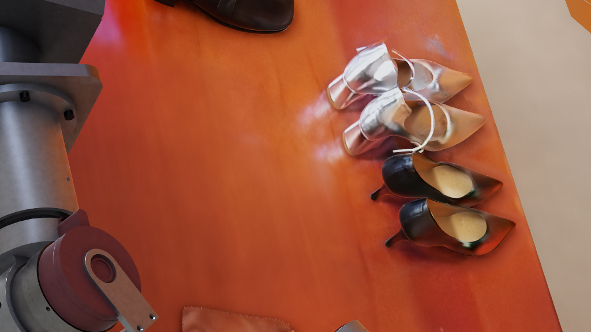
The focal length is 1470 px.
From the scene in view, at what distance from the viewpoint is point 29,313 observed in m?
1.324

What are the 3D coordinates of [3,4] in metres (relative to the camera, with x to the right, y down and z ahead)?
(-0.288, -0.159, 1.450)

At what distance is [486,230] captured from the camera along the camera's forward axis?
2.156 m

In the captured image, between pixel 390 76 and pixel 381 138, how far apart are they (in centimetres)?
9.1

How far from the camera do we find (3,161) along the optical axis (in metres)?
1.396

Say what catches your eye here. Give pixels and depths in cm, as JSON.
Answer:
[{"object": "silver block heel shoe", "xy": [440, 131], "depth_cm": 225.2}, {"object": "black pointed pump", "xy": [419, 181], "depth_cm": 207.6}]

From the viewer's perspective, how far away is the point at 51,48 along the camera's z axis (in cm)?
151.2

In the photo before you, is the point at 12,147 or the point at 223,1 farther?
the point at 223,1

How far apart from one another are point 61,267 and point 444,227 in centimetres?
95.7

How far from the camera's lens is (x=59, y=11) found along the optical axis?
1.457m

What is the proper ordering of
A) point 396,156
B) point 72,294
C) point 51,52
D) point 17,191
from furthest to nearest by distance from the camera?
1. point 396,156
2. point 51,52
3. point 17,191
4. point 72,294

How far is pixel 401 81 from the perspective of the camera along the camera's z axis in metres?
2.262

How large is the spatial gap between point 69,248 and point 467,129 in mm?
1054

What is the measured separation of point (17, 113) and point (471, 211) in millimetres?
947

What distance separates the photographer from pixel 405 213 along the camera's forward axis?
2.052 m

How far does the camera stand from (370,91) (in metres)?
2.155

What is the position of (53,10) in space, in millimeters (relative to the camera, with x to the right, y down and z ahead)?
(-240, -155, 1456)

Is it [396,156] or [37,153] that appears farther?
[396,156]
